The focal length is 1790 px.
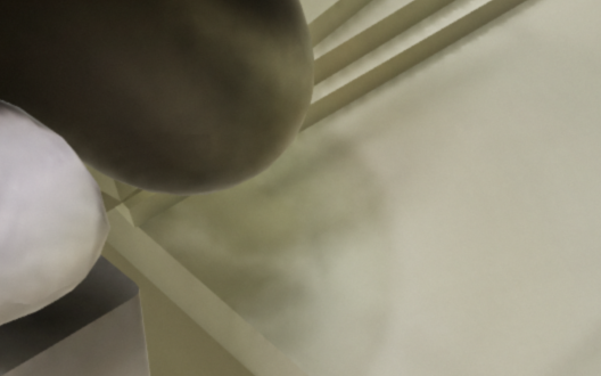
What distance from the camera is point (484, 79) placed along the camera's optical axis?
422 mm

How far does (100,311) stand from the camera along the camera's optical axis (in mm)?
341

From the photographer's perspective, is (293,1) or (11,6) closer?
(11,6)

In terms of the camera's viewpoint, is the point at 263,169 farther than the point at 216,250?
No

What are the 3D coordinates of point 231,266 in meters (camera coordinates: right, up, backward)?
(-0.015, -0.017, -0.390)

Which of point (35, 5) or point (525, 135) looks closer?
point (35, 5)

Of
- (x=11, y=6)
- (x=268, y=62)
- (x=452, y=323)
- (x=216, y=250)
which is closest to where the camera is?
(x=11, y=6)

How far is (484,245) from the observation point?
0.381 metres

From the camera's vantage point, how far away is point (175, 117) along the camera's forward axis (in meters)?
0.332

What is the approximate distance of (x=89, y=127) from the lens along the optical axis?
0.339 metres

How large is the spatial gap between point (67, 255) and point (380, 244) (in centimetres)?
9.7

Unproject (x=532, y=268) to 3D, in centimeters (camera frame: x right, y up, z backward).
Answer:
(4.8, -1.7, -37.3)

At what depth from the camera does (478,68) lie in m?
0.425

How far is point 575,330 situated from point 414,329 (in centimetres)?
3.3

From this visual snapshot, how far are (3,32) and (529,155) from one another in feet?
0.431

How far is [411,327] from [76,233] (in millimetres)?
87

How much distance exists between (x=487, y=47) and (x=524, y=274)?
78 millimetres

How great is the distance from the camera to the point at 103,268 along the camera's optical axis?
1.153 ft

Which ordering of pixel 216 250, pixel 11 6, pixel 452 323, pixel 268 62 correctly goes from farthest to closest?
pixel 216 250 > pixel 452 323 > pixel 268 62 > pixel 11 6

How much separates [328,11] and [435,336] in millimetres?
93

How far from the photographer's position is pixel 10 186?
297 mm

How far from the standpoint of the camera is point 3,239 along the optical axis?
298mm

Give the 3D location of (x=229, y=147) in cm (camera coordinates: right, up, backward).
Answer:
(-1.4, 0.8, -34.1)
